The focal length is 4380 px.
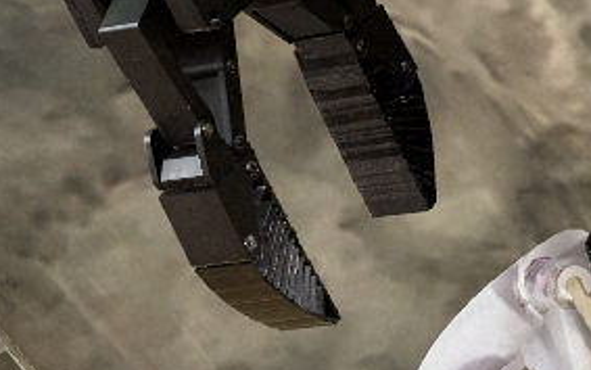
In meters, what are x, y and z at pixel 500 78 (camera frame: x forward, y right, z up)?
(2.542, 0.118, 0.062)

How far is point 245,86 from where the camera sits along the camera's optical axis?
2544mm

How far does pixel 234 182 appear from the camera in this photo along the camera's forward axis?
146.6 cm

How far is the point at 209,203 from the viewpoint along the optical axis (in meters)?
1.463

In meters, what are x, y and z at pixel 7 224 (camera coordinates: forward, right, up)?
(2.501, -0.165, -0.023)

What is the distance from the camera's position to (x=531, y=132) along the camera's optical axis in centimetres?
252.3

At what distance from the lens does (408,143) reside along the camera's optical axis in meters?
1.552

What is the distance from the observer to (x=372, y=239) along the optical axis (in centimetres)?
249.0

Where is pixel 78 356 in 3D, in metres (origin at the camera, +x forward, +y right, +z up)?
(2.457, -0.122, -0.096)

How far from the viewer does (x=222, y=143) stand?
1464 mm

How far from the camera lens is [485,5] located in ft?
8.424

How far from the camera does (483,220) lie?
249.4cm
